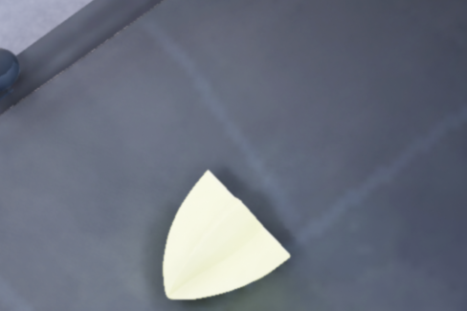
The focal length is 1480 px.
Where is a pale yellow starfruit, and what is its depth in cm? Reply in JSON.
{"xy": [207, 263], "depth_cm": 61.0}
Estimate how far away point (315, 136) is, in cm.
66.7
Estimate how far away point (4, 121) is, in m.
0.677
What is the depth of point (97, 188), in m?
0.659
